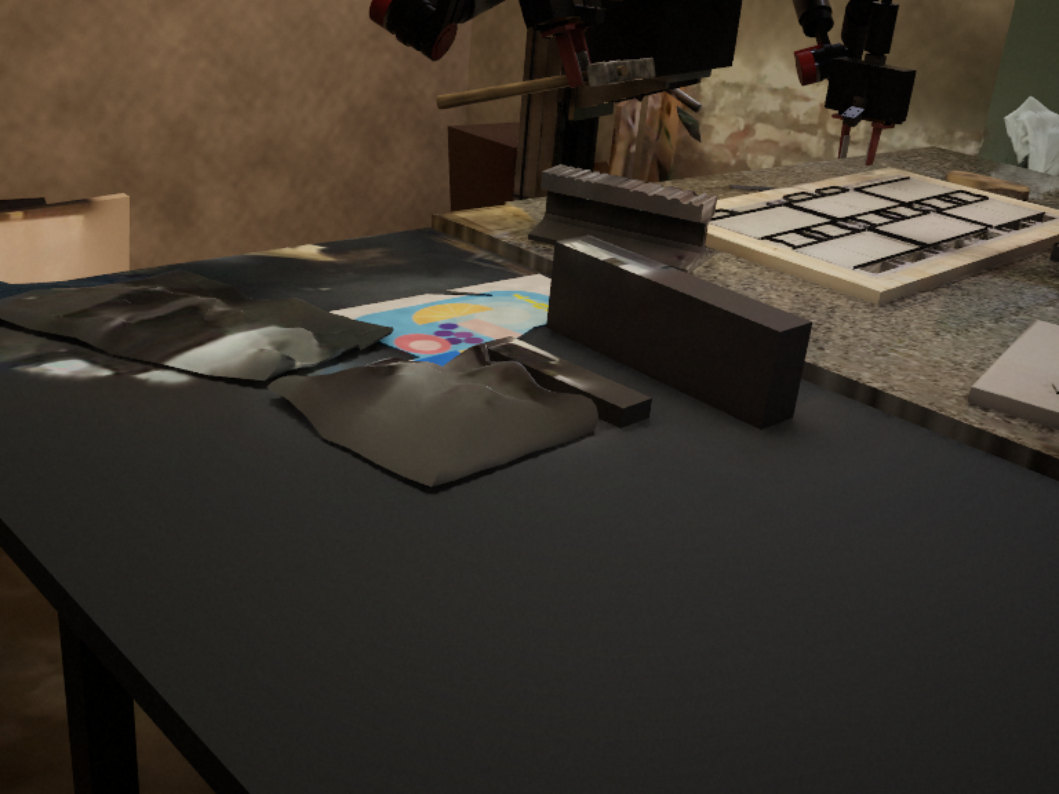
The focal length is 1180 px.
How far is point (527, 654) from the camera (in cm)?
82.0
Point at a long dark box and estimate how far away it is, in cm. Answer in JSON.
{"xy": [691, 342], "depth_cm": 123.7}
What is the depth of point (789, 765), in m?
0.738
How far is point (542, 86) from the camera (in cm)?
157.7
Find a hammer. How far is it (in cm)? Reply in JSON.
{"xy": [495, 93], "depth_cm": 161.7}
